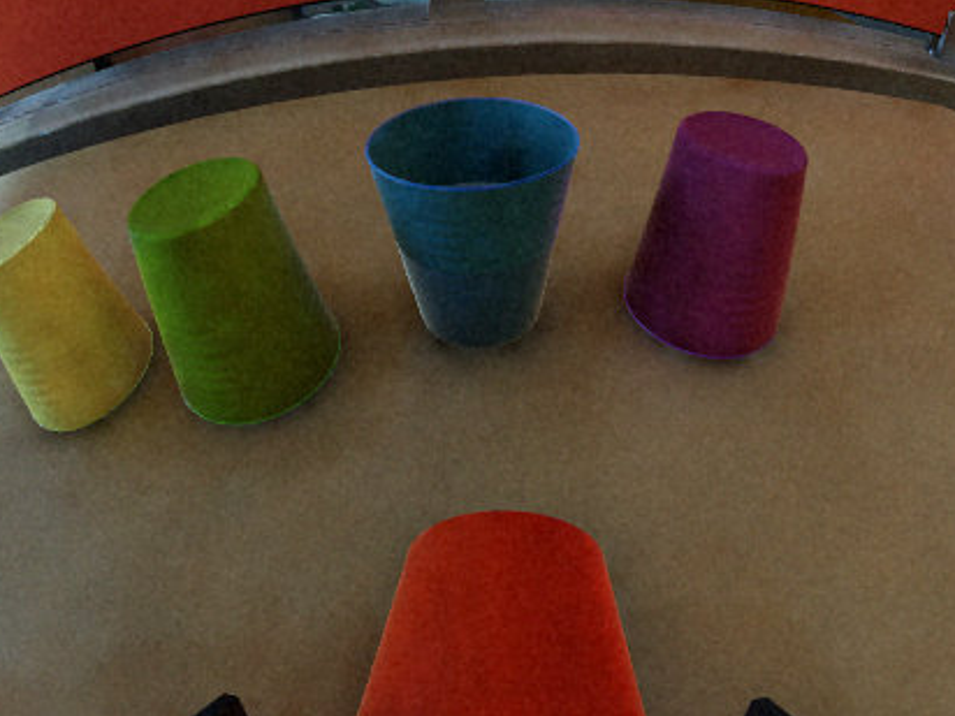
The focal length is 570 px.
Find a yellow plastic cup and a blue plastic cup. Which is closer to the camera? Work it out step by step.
Yellow plastic cup: at (70, 383), depth ≈ 19.3 cm
Blue plastic cup: at (513, 163), depth ≈ 23.3 cm
Comparison: 19.3 < 23.3
Closer to the camera: yellow plastic cup
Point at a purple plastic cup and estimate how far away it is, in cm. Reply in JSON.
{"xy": [728, 161], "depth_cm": 18.0}
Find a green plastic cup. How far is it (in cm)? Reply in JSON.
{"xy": [237, 332], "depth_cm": 18.4}
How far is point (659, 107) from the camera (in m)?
0.41
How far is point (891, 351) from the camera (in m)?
0.23
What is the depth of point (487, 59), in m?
0.46
